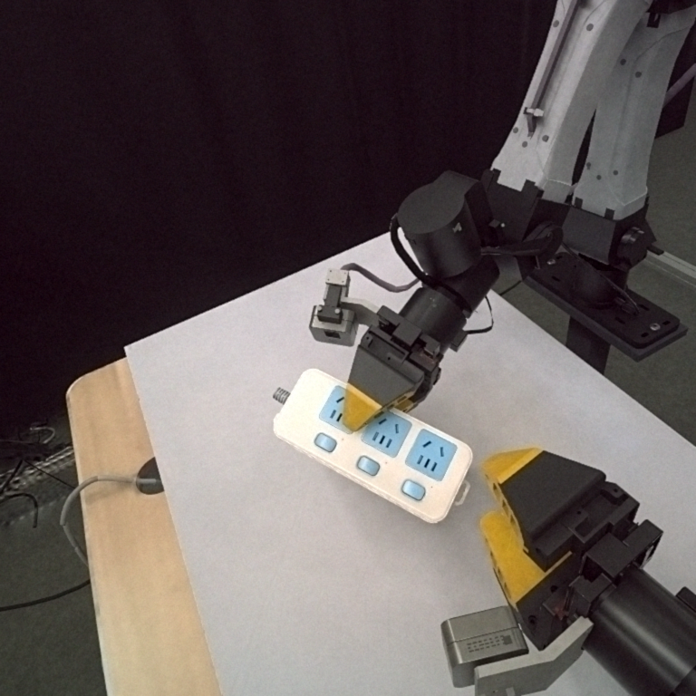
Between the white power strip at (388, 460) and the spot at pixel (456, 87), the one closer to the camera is the white power strip at (388, 460).
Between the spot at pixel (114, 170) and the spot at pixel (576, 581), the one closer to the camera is the spot at pixel (576, 581).
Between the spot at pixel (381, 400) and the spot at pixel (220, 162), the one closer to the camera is the spot at pixel (381, 400).
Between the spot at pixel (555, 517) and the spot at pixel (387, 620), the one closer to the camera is the spot at pixel (555, 517).
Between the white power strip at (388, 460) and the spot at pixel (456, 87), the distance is 159.7 cm.
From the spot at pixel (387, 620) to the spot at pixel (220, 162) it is 132.0 cm.
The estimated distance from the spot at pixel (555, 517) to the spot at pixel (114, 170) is 139.0 cm.
